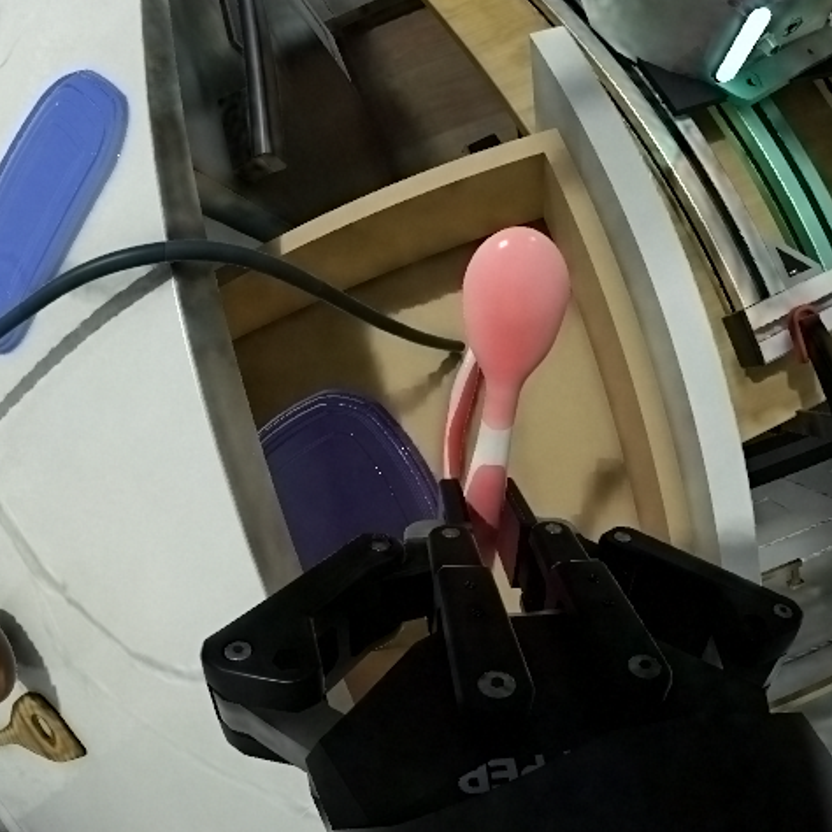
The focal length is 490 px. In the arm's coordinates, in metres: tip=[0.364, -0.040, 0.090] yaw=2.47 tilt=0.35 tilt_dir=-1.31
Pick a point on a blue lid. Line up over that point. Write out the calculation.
Blue lid: pixel (35, 234)
Where the gripper would land: (504, 447)
Offset right in the image ≈ -0.219 m
Offset up in the image ≈ 0.124 m
Image right, in the arm's axes = (cos(yaw), sin(yaw)) = (cos(2.47), sin(2.47)) = (-0.783, 0.622)
Image up, in the arm's axes = (-sin(yaw), cos(yaw)) = (-0.622, -0.783)
Move = offset right × image right + offset up × image up = -0.219 × (-0.783, 0.622) + 0.124 × (-0.622, -0.783) = (0.094, -0.233) m
Target = tip + move = (0.364, -0.040) + (0.094, -0.233) = (0.458, -0.273) m
Distance to move = √(0.094² + (-0.233)²) = 0.251 m
Already lined up (within 0.02 m)? 0.251 ≥ 0.02, so no
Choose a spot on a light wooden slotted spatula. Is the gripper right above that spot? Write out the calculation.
Light wooden slotted spatula: pixel (21, 729)
Where the gripper would land: (504, 447)
Offset right in the image ≈ -0.316 m
Offset up in the image ≈ -0.209 m
Image right, in the arm's axes = (cos(yaw), sin(yaw)) = (cos(2.47), sin(2.47)) = (-0.783, 0.622)
Image up, in the arm's axes = (-sin(yaw), cos(yaw)) = (-0.622, -0.783)
Move = offset right × image right + offset up × image up = -0.316 × (-0.783, 0.622) + (-0.209) × (-0.622, -0.783) = (0.377, -0.033) m
Target = tip + move = (0.364, -0.040) + (0.377, -0.033) = (0.741, -0.073) m
Distance to move = √(0.377² + (-0.033)²) = 0.378 m
Lined up (within 0.02 m)? 0.378 ≥ 0.02, so no
